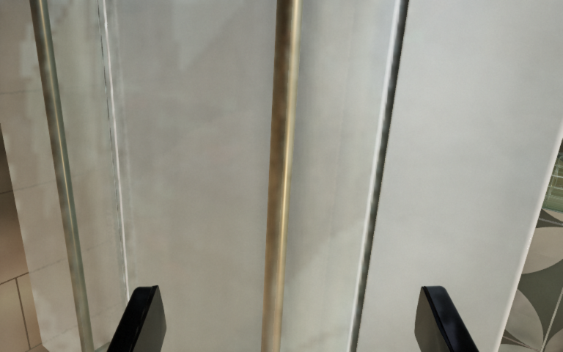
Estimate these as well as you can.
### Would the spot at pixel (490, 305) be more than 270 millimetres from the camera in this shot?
no

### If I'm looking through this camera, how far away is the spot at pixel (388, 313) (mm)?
230

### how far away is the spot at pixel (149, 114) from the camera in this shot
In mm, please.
310

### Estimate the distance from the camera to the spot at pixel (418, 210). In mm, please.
204

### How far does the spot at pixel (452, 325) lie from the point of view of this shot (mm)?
115

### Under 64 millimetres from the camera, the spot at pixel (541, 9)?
no

